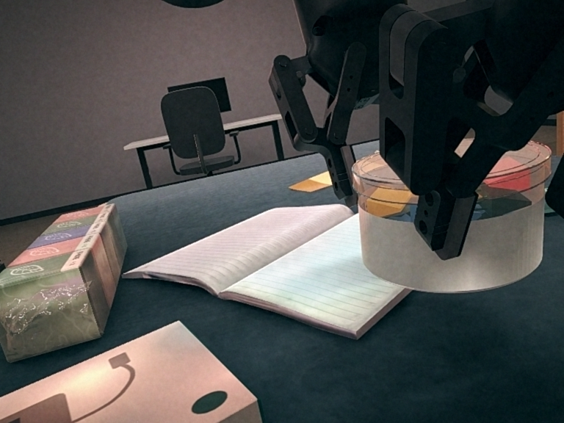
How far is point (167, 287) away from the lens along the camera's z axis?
1.379 feet

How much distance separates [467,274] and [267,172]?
76.7 centimetres

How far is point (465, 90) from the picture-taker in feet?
0.537

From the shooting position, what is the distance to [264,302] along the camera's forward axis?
33.0 cm

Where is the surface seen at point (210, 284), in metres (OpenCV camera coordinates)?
(-0.061, 0.063, 0.379)

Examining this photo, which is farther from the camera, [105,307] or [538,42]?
[105,307]

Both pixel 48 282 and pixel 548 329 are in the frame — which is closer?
pixel 548 329

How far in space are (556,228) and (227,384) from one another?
325 mm

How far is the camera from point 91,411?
0.710ft

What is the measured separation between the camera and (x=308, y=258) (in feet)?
1.279

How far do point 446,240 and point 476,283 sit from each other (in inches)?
1.60

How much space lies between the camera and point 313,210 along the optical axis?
0.533 meters

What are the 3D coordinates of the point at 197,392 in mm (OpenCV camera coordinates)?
(-41, 88, 216)

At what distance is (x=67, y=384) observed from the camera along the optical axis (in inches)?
9.60

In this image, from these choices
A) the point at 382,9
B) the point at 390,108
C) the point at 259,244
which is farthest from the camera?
the point at 259,244

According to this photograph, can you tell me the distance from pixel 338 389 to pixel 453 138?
14.3 cm

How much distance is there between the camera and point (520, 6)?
12.4cm
